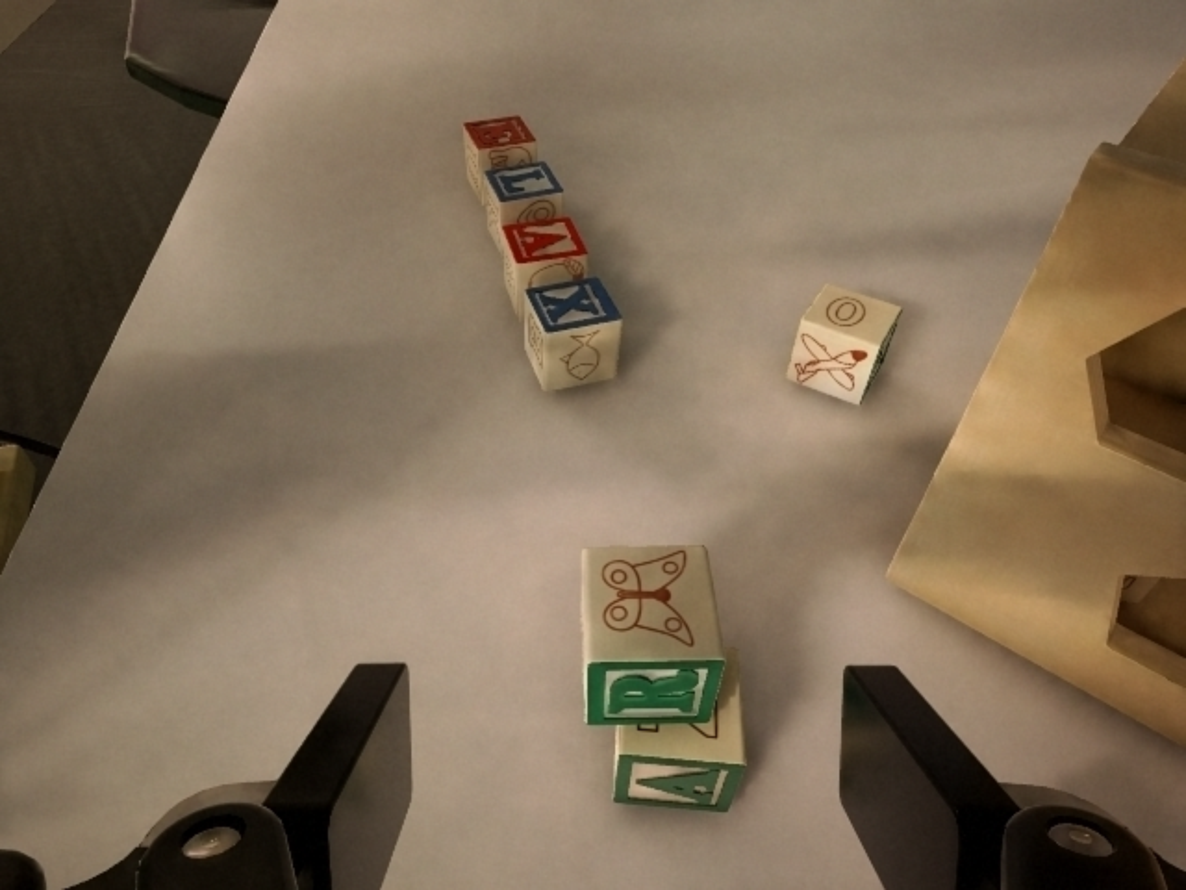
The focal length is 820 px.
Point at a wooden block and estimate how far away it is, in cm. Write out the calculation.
Position in the image: (693, 766)
Opposite edges: (617, 729), (743, 729)
Size in the image = 743 - 617 = 126 px
Actual size ~ 3.0 cm
Depth = focal length * actual size / size in the image = 820 * 3.0 / 126 = 19.5 cm
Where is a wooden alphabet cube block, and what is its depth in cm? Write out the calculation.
Position in the image: (671, 605)
Opposite edges: (654, 547), (654, 724)
Size in the image = 724 - 547 = 177 px
Actual size ~ 4.1 cm
Depth = focal length * actual size / size in the image = 820 * 4.1 / 177 = 19.0 cm
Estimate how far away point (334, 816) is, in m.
0.082
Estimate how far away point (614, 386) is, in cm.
32.1
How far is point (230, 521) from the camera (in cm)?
27.0
